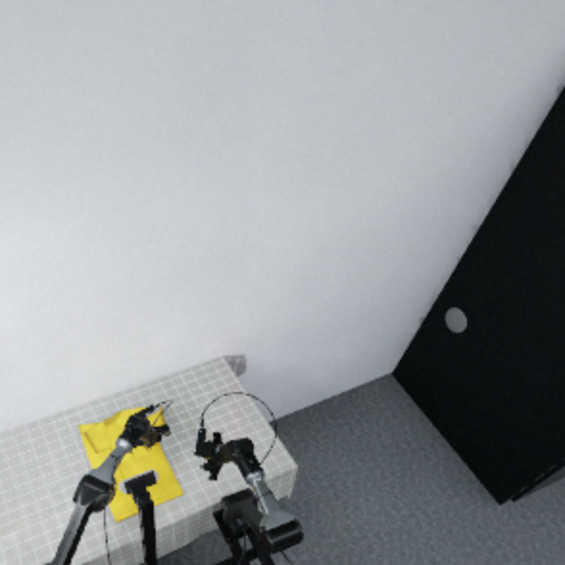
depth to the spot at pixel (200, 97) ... 1.3 m
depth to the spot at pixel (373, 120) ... 1.7 m
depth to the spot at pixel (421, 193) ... 2.1 m
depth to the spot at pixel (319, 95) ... 1.5 m
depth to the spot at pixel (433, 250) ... 2.4 m
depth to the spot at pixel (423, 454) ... 2.7 m
